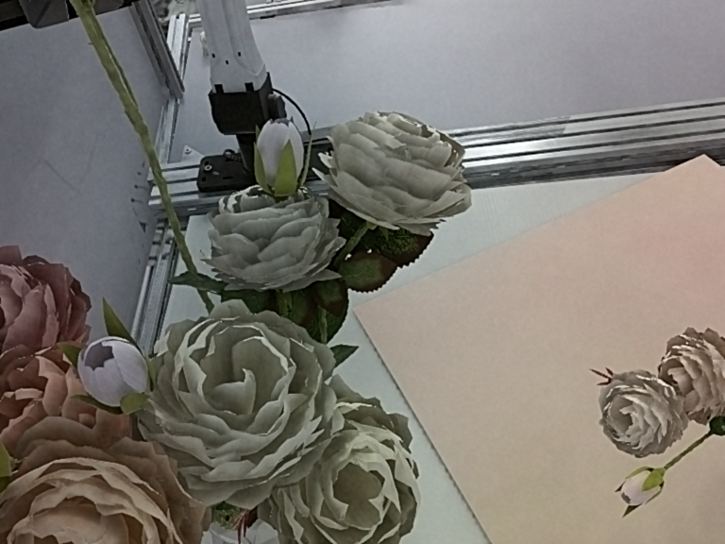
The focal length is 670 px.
Depth of point (324, 122) from the viewer?
1. 106 cm 2. 16 cm 3. 30 cm 4. 57 cm
1. 106 cm
From the viewpoint of this shot, is the white flower stem at pixel (415, 161) under 20 cm away?
1. No 2. Yes
1. No
Which is the more faraway one, the pale flower stem at pixel (699, 392) or point (273, 31)?
1. the pale flower stem at pixel (699, 392) 2. point (273, 31)
2. point (273, 31)
Point (342, 160): more than 40 cm from the lens or not?
1. No 2. Yes
1. No
Estimate depth: point (177, 402).
1. 32 cm 2. 15 cm 3. 48 cm 4. 22 cm
4. 22 cm
how far point (273, 31) from the white flower stem at pixel (415, 161)
1. 341 cm 2. 193 cm 3. 109 cm 4. 62 cm
3. 109 cm
